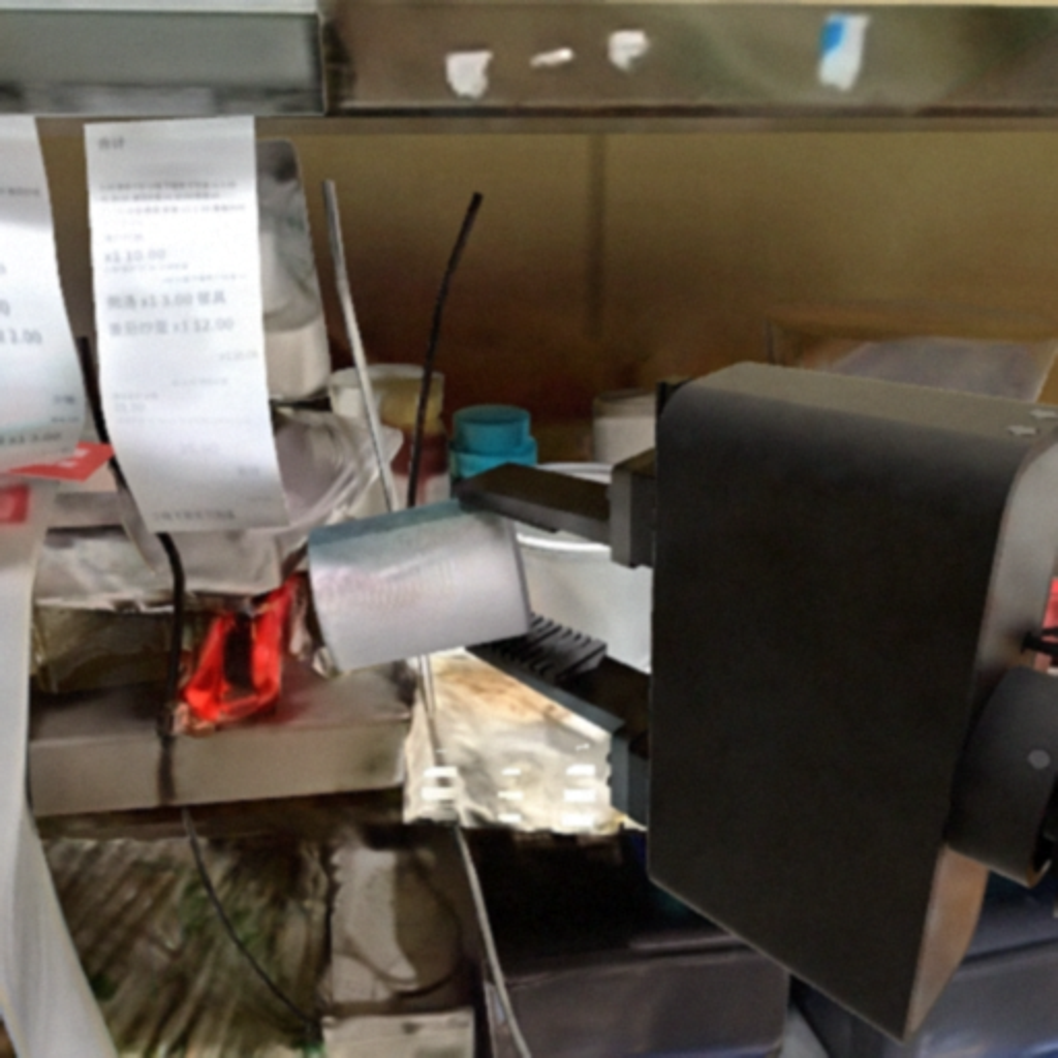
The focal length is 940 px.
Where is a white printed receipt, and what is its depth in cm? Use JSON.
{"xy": [201, 375], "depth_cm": 32.2}
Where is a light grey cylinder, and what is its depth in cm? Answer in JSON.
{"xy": [418, 577], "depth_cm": 26.5}
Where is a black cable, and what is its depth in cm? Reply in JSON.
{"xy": [178, 573], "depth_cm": 38.0}
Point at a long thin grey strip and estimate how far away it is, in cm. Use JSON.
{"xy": [391, 490], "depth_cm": 38.6}
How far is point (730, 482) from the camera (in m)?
0.196
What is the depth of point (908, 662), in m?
0.180
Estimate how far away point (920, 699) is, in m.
0.180
